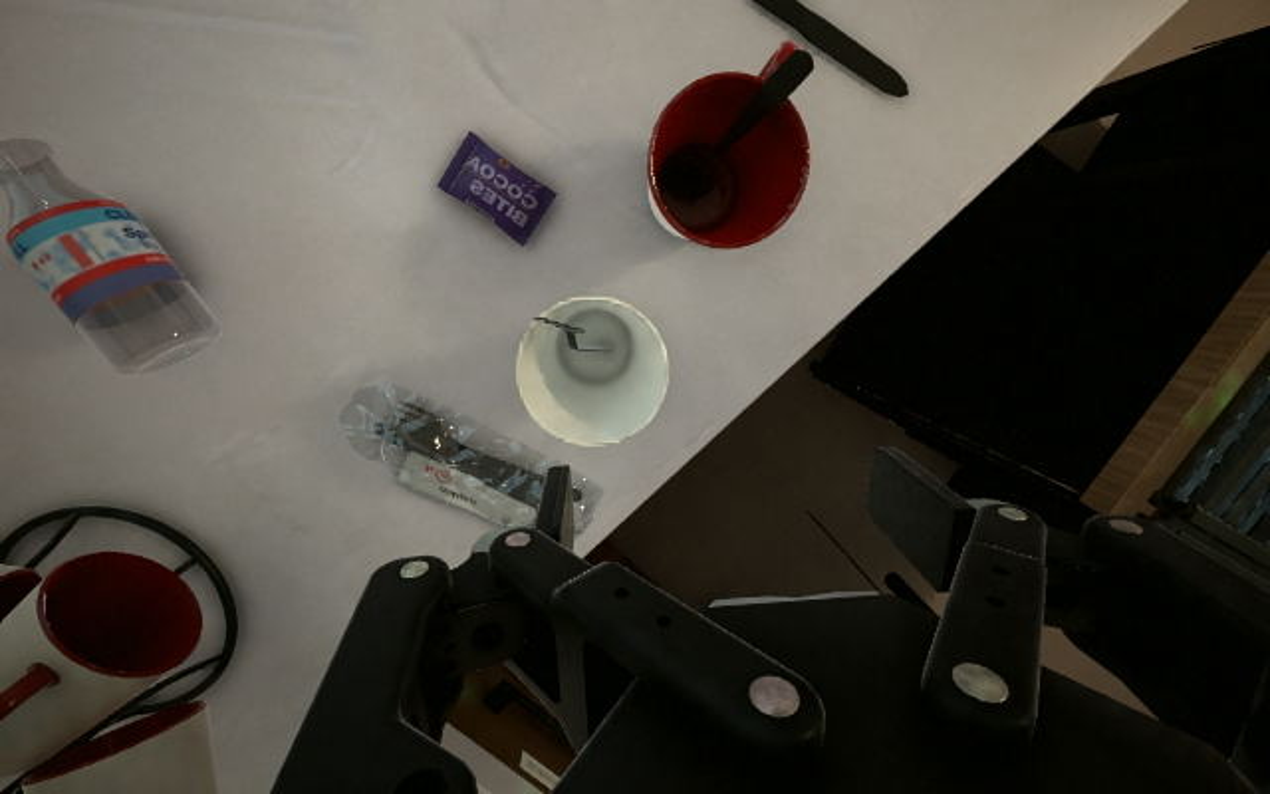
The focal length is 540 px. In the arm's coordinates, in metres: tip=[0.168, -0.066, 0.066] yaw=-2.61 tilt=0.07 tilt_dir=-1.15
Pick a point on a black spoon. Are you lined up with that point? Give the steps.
Black spoon: at (689, 183)
Where the gripper would land: (660, 373)
Offset right in the picture ≈ 0.031 m
Offset up in the picture ≈ 0.114 m
Picture right, in the arm's axes = (cos(yaw), sin(yaw)) = (cos(-2.61), sin(-2.61)) = (-0.862, -0.507)
Picture up, in the arm's axes = (-sin(yaw), cos(yaw)) = (0.507, -0.862)
Move = offset right × picture right + offset up × picture up = 0.031 × (-0.862, -0.507) + 0.114 × (0.507, -0.862) = (0.031, -0.114) m
New position = tip + move = (0.168, -0.066) + (0.031, -0.114) = (0.199, -0.180) m
Length of the move = √(0.031² + (-0.114)²) = 0.118 m
Lined up (within 0.02 m)? 0.118 ≥ 0.02, so no
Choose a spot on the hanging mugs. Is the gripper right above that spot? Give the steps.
Hanging mugs: at (56, 630)
Where the gripper would land: (660, 373)
Offset right in the picture ≈ -0.365 m
Offset up in the picture ≈ -0.140 m
Picture right, in the arm's axes = (cos(yaw), sin(yaw)) = (cos(-2.61), sin(-2.61)) = (-0.862, -0.507)
Picture up, in the arm's axes = (-sin(yaw), cos(yaw)) = (0.507, -0.862)
Move = offset right × picture right + offset up × picture up = -0.365 × (-0.862, -0.507) + (-0.140) × (0.507, -0.862) = (0.244, 0.306) m
New position = tip + move = (0.168, -0.066) + (0.244, 0.306) = (0.412, 0.240) m
Length of the move = √(0.244² + 0.306²) = 0.391 m
Lined up (within 0.02 m)? 0.391 ≥ 0.02, so no
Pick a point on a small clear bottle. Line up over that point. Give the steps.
Small clear bottle: at (116, 300)
Where the gripper would land: (660, 373)
Offset right in the picture ≈ -0.321 m
Offset up in the picture ≈ 0.050 m
Picture right, in the arm's axes = (cos(yaw), sin(yaw)) = (cos(-2.61), sin(-2.61)) = (-0.862, -0.507)
Picture up, in the arm's axes = (-sin(yaw), cos(yaw)) = (0.507, -0.862)
Move = offset right × picture right + offset up × picture up = -0.321 × (-0.862, -0.507) + 0.050 × (0.507, -0.862) = (0.302, 0.120) m
New position = tip + move = (0.168, -0.066) + (0.302, 0.120) = (0.470, 0.054) m
Length of the move = √(0.302² + 0.120²) = 0.325 m
Lined up before the move (within 0.02 m)? 0.325 ≥ 0.02, so no
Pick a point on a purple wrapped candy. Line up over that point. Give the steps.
Purple wrapped candy: at (485, 165)
Where the gripper would land: (660, 373)
Offset right in the picture ≈ -0.106 m
Offset up in the picture ≈ 0.128 m
Picture right, in the arm's axes = (cos(yaw), sin(yaw)) = (cos(-2.61), sin(-2.61)) = (-0.862, -0.507)
Picture up, in the arm's axes = (-sin(yaw), cos(yaw)) = (0.507, -0.862)
Move = offset right × picture right + offset up × picture up = -0.106 × (-0.862, -0.507) + 0.128 × (0.507, -0.862) = (0.156, -0.057) m
New position = tip + move = (0.168, -0.066) + (0.156, -0.057) = (0.324, -0.123) m
Length of the move = √(0.156² + (-0.057)²) = 0.166 m
Lined up before the move (within 0.02 m)? 0.166 ≥ 0.02, so no
